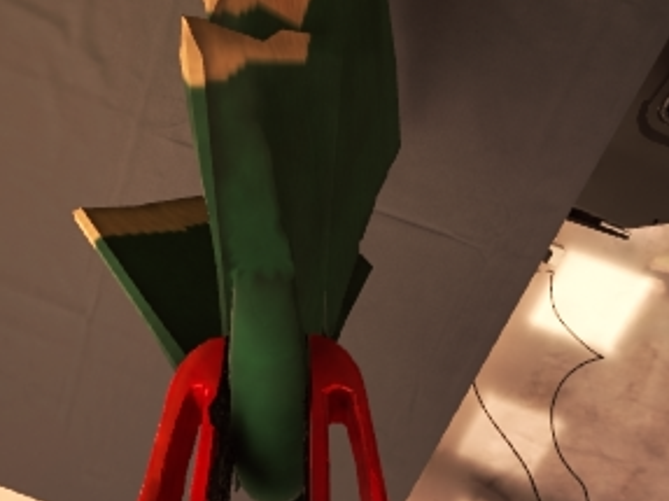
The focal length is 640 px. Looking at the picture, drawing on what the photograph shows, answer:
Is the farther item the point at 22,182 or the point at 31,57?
the point at 22,182

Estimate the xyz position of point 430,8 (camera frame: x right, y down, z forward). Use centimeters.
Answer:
(8.8, -22.4, 57.7)

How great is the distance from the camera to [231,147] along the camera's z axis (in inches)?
4.13

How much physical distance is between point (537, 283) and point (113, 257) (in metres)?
1.666

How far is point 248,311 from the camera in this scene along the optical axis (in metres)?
0.100

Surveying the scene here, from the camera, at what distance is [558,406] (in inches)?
74.44

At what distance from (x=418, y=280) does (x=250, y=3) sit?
0.609m

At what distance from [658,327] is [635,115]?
2.621 ft

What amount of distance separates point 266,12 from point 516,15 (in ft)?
1.714

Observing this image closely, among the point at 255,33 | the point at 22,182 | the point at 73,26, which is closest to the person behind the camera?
the point at 255,33

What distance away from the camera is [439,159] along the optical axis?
64.1 cm

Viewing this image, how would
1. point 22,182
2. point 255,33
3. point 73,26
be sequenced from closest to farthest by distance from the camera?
1. point 255,33
2. point 73,26
3. point 22,182

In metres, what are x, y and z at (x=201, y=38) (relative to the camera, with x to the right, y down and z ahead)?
(-0.021, -0.033, 0.096)

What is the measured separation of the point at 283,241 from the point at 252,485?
0.127ft

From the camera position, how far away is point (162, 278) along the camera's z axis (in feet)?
0.558

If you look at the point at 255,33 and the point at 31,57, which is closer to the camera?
the point at 255,33

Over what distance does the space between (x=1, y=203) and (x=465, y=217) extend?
1.651ft

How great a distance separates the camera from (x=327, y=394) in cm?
10.2

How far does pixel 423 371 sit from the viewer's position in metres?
0.754

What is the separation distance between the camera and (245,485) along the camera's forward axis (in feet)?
0.352

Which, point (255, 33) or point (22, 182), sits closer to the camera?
point (255, 33)

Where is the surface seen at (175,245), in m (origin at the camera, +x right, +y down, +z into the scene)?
(-0.047, -0.002, 0.188)

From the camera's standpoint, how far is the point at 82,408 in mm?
814
